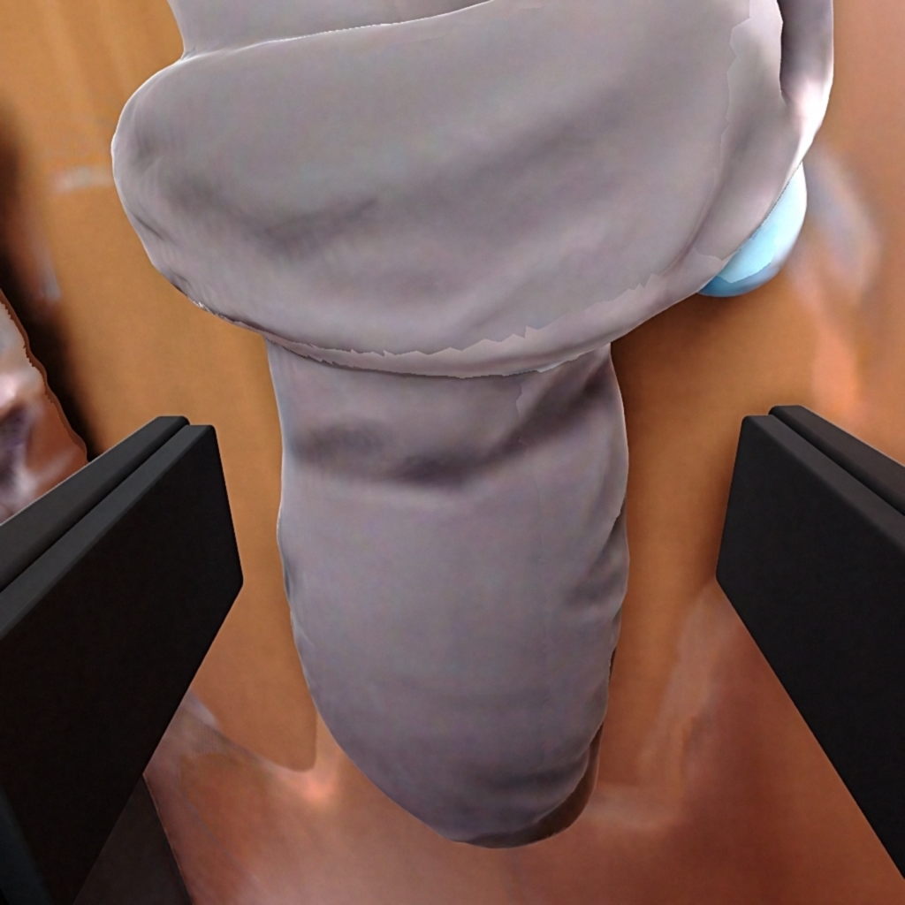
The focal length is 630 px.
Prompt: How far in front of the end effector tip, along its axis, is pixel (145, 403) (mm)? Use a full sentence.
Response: Along the gripper's pointing direction, pixel (145, 403) lies ahead of the fingertips by 59 millimetres.

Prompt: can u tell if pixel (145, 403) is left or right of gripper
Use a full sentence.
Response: To reach pixel (145, 403), the hand has to go left.

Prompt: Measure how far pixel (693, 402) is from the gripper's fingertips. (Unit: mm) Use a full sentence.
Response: The Euclidean distance from the gripper fingertips to pixel (693, 402) is 34 millimetres.

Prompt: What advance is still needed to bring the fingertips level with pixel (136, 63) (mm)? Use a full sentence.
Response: To be level with pixel (136, 63), the gripper must still advance 53 millimetres.

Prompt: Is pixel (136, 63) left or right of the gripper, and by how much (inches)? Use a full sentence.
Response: The off-center distance of pixel (136, 63) from the gripper centerline is 2.2 inches to the left.

